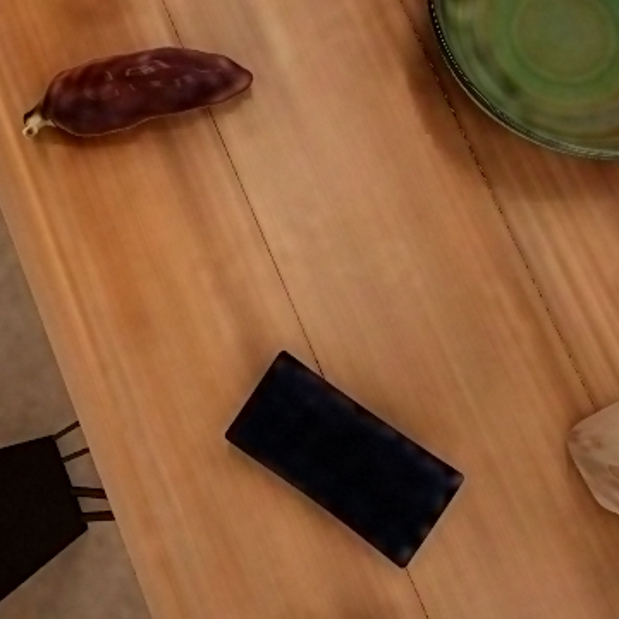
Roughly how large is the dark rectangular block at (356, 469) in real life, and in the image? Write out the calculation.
Physical span ≈ 12.5 cm
Edge pixels: (251, 395), (434, 523)
Apparent span = √((434 − 251)² + (523 − 395)²) = 223 px
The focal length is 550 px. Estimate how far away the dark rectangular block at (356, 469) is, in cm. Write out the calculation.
Distance = focal length × physical span / apparent span = 550 × 12.5 / 223 = 30.8 cm
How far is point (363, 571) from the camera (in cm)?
32.8
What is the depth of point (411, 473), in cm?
30.8
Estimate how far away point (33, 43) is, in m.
0.37
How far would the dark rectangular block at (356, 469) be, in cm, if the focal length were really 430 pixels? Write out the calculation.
Distance = focal length × physical span / apparent span = 430 × 12.5 / 223 = 24.1 cm
